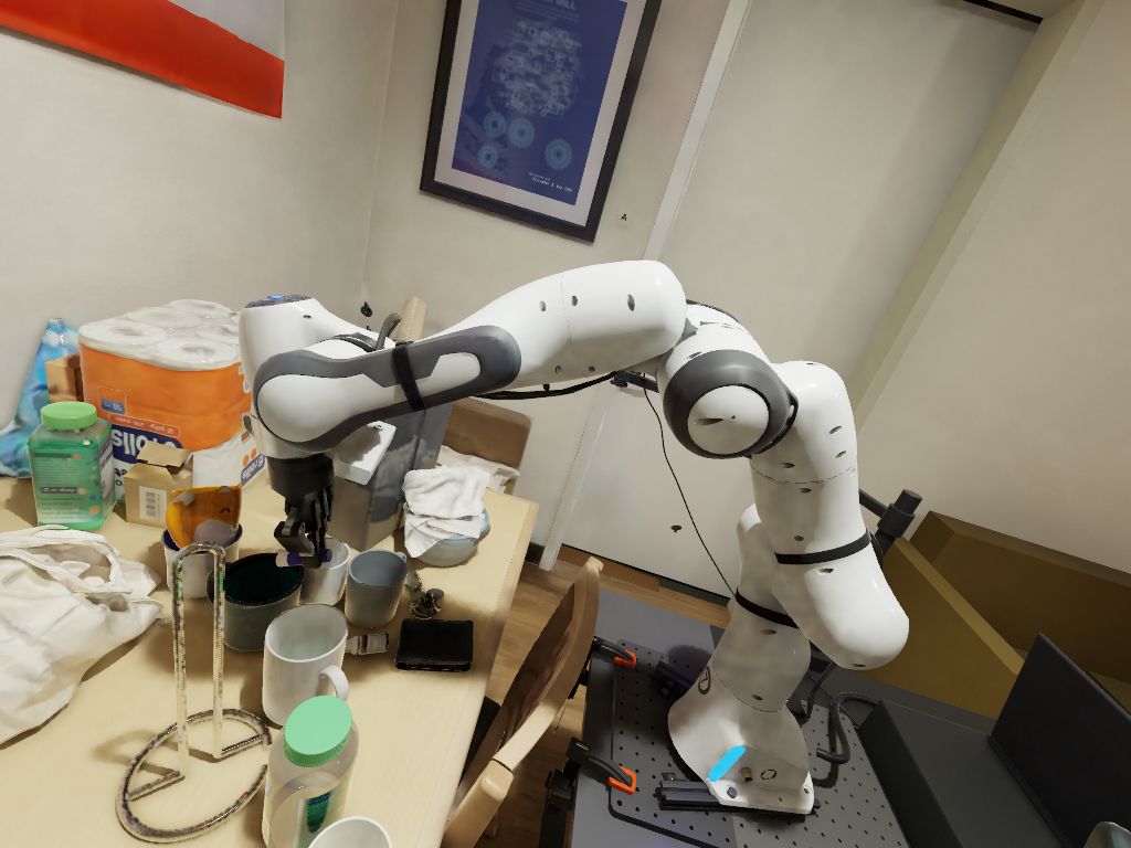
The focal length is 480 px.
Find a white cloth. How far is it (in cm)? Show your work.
Pixel: (431, 499)
Edges: (409, 512), (483, 507)
Apparent span = sqrt((483 - 409)^2 + (512 - 507)^2) = 74 px
Actual span: about 15.1 cm
Depth = focal length * actual span / apparent span = 480 * 15.1 / 74 = 97.9 cm
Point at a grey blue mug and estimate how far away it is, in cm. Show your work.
Pixel: (382, 591)
Edges: (346, 585), (401, 591)
Apparent span = sqrt((401 - 346)^2 + (591 - 585)^2) = 55 px
Actual span: about 8.1 cm
Depth = focal length * actual span / apparent span = 480 * 8.1 / 55 = 70.7 cm
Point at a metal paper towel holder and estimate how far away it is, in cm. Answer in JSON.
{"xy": [193, 830], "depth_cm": 47.5}
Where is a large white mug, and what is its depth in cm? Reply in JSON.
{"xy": [303, 633], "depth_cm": 62.8}
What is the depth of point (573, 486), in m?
2.034
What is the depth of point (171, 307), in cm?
92.0
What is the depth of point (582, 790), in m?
0.661
